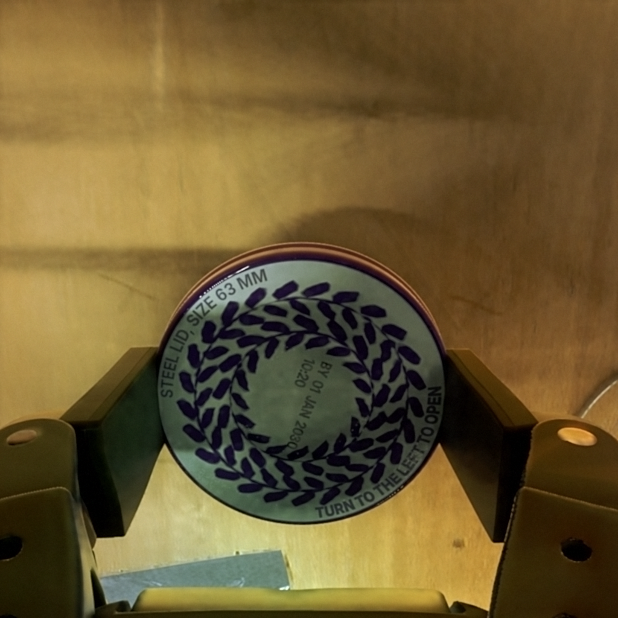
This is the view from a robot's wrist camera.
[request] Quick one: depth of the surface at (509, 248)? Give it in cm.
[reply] 15.6 centimetres
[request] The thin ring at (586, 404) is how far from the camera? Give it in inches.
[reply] 6.6 inches
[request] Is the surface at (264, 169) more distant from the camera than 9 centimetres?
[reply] Yes
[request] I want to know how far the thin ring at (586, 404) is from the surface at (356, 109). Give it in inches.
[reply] 4.8 inches
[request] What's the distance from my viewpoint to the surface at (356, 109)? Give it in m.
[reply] 0.145 metres
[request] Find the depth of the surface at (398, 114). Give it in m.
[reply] 0.145 metres
